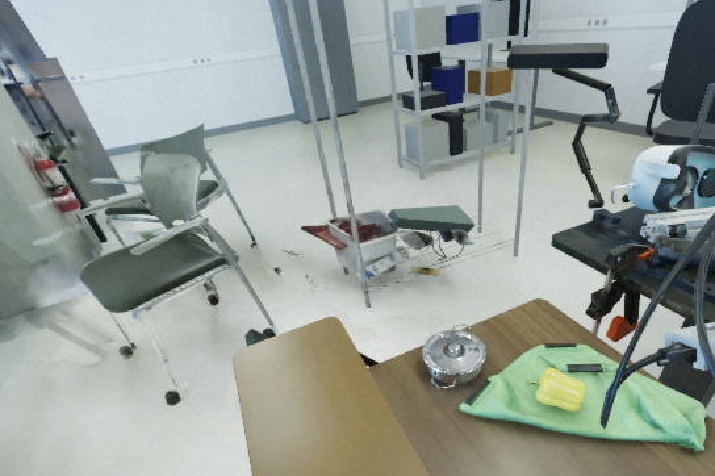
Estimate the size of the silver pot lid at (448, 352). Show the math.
True size ≈ 9.8 cm
Opposite edges: (423, 352), (485, 352)
Size in the image = 485 - 423 = 62 px
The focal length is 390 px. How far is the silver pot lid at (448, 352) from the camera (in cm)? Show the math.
Depth = focal length · true size / size in the image = 390 · 9.8 / 62 = 61.6 cm
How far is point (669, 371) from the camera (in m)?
0.727
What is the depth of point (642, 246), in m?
0.667
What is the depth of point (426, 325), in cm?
178.9
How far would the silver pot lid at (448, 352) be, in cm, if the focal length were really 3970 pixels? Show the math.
Depth = focal length · true size / size in the image = 3970 · 9.8 / 62 = 627.5 cm
